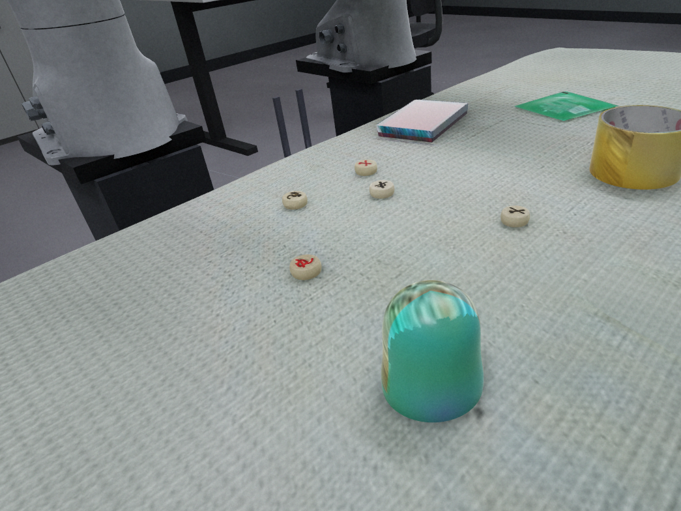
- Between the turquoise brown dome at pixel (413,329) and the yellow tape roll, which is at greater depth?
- It's the yellow tape roll.
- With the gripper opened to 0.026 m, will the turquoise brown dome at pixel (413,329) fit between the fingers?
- no
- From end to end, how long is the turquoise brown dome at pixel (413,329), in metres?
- Somewhere around 0.078 m.
